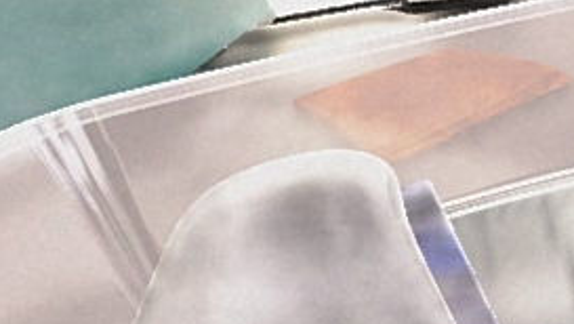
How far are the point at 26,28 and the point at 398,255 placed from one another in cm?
43.8

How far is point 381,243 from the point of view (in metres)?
0.084

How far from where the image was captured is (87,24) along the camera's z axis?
0.487m

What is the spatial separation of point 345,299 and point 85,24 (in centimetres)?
48.0

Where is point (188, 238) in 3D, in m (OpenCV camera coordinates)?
(-0.017, 0.015, 0.101)

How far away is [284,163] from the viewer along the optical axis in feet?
0.380

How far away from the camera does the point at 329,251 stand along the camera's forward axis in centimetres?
8.2

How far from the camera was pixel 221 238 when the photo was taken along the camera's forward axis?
3.68 inches

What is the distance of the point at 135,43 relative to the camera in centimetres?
53.2

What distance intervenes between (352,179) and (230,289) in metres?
0.035

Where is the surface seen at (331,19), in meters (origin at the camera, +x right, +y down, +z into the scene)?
(0.076, -0.223, 0.649)

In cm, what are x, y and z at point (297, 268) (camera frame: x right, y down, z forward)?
(0.4, 1.9, 8.1)

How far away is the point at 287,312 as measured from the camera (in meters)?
0.076

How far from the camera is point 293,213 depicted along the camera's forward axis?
9.2 cm

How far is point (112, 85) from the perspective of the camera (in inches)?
19.11
